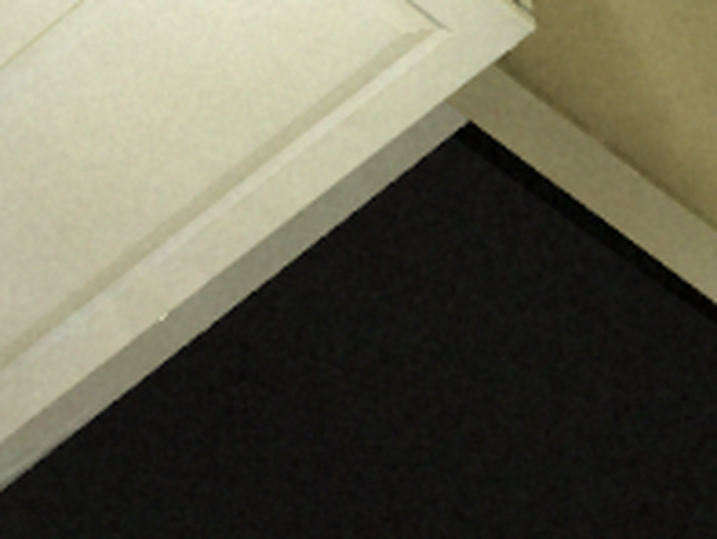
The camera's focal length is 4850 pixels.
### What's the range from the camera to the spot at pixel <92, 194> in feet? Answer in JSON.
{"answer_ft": 14.6}

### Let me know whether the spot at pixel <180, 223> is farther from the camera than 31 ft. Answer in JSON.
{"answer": false}

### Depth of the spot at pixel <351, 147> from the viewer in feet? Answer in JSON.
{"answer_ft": 14.5}

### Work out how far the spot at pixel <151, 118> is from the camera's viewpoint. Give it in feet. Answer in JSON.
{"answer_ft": 14.4}

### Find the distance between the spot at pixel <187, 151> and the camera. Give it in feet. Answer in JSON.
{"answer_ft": 14.5}

